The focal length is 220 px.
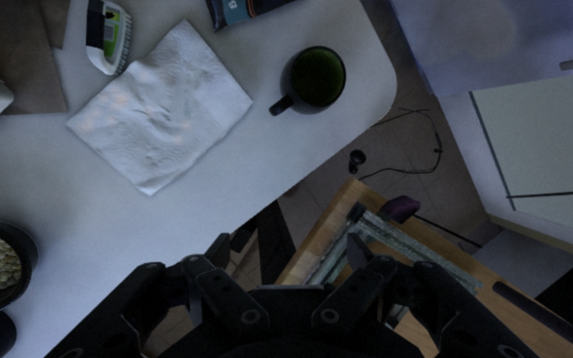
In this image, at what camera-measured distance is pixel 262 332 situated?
68 mm

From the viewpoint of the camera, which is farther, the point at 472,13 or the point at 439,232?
the point at 439,232

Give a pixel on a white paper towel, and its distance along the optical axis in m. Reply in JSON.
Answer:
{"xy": [171, 109], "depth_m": 0.412}

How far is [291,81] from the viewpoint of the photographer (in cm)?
33.2

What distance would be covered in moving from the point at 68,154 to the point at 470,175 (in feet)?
6.334

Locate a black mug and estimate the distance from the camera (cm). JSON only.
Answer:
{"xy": [304, 92], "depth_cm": 43.9}

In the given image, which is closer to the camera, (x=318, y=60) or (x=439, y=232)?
(x=318, y=60)

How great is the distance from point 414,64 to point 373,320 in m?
1.508

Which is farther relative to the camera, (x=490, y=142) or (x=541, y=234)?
(x=541, y=234)

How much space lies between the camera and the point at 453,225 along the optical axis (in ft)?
5.020

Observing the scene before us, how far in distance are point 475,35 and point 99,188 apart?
1.298m

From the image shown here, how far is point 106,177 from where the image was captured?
423 mm

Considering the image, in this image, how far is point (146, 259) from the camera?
1.547ft

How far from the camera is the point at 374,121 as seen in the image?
1.585ft

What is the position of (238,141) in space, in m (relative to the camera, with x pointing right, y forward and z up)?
(-0.095, 0.447, 0.076)

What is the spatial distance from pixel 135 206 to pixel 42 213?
6.28 inches

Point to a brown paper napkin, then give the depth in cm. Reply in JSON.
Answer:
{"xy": [53, 12], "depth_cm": 35.5}

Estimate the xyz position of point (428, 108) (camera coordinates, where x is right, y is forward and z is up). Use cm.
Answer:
(84.1, 130.2, 41.9)

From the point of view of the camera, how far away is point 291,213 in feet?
4.313

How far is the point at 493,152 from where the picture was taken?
1209mm
